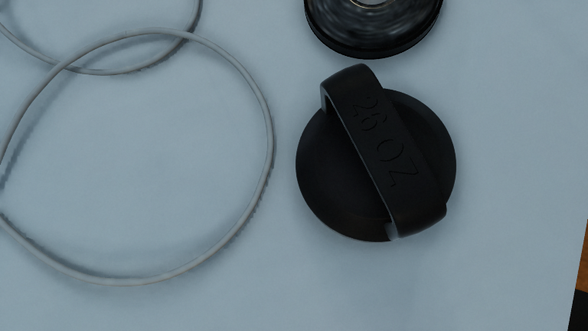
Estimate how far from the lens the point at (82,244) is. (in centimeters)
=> 20.2
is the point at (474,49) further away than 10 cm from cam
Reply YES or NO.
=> YES
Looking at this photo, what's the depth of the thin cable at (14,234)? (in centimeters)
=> 20.4
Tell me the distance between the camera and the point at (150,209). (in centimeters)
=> 20.1
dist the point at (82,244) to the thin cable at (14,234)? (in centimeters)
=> 3.9
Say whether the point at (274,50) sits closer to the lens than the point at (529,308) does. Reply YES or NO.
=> NO
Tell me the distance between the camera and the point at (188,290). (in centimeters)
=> 18.9
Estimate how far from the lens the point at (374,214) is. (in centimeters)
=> 16.0
